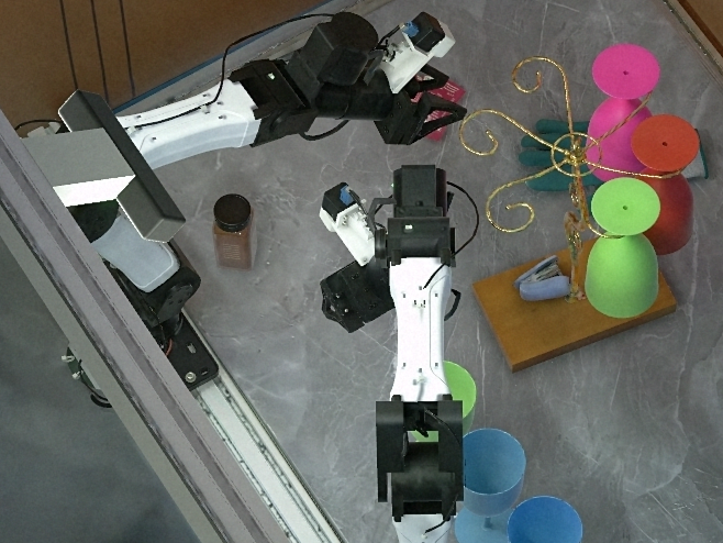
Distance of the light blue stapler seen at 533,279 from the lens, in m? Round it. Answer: approximately 4.3 metres
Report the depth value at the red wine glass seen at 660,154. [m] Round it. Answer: approximately 4.1 metres
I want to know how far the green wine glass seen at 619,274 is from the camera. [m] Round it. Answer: approximately 4.1 metres
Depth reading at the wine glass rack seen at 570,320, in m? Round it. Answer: approximately 4.3 metres
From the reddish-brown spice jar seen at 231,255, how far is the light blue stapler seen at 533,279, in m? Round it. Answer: approximately 0.4 metres
